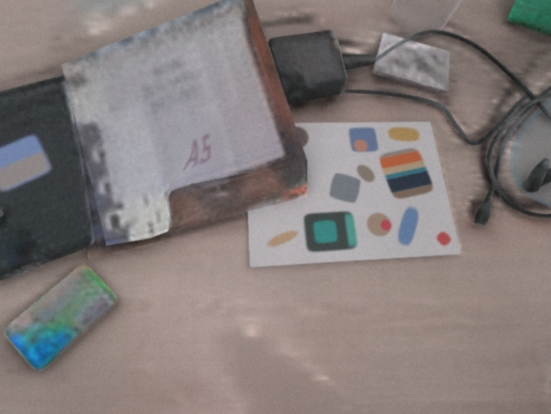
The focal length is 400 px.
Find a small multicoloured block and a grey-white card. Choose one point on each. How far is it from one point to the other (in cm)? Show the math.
Small multicoloured block: at (71, 310), depth ≈ 33.0 cm
Grey-white card: at (408, 70), depth ≈ 44.5 cm
Difference across the image ≈ 39.8 cm
Depth difference = 44.5 − 33.0 = 11.5 cm
Distance = √(difference across the image² + depth difference²) = √(39.8² + 11.5²) = 41.4 cm
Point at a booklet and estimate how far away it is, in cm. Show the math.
Position in the image: (201, 122)
Edges: (81, 155), (283, 92)
Size in the image = √((283 − 81)² + (155 − 92)²) = 212 px
Physical size ≈ 20.0 cm
Depth = focal length × physical size ÷ size in the image = 400 × 20.0 ÷ 212 = 37.7 cm
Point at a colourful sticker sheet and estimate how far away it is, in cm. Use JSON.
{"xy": [352, 171], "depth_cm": 40.1}
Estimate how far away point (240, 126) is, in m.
0.37
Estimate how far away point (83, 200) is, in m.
0.36
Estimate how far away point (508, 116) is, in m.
0.44
